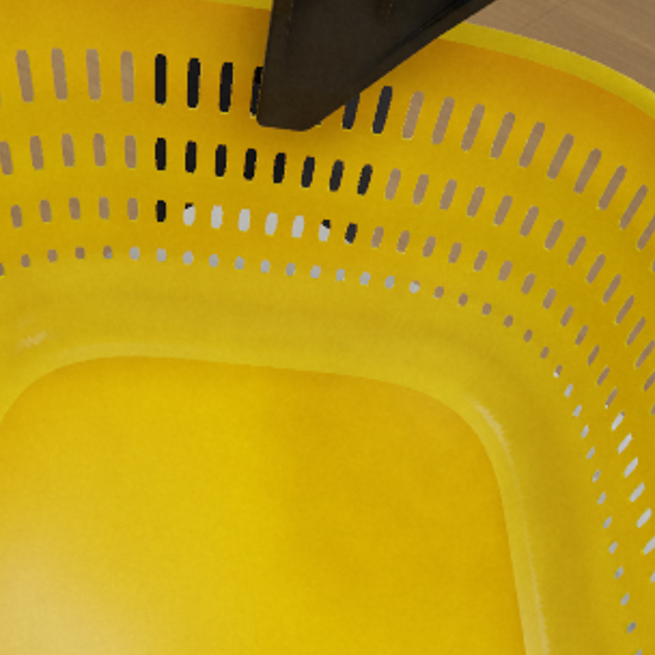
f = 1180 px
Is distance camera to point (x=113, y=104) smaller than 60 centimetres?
Yes.
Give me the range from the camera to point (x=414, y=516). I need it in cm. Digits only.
27.6
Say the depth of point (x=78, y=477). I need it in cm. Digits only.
26.9
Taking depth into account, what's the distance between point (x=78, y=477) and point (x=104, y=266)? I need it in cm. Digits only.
5.7
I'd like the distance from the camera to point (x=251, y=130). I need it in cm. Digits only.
28.6
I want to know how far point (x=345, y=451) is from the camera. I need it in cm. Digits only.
28.6
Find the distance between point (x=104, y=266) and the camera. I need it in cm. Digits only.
29.8
